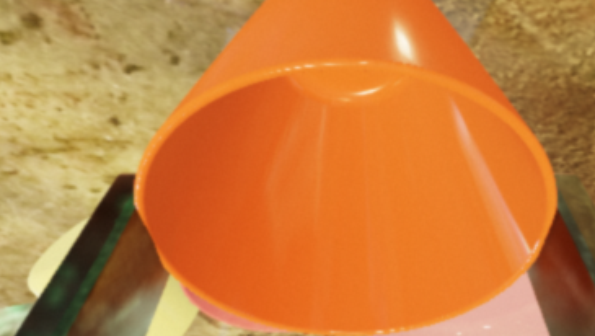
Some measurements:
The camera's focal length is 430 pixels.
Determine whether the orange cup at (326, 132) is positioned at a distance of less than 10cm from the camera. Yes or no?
No.
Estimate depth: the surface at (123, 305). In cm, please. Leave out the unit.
7.9
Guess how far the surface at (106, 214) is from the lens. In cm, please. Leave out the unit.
8.0
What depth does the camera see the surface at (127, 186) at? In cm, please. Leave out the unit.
8.5
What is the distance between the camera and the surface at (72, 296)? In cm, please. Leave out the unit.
6.9
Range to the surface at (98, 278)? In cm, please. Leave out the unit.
7.1
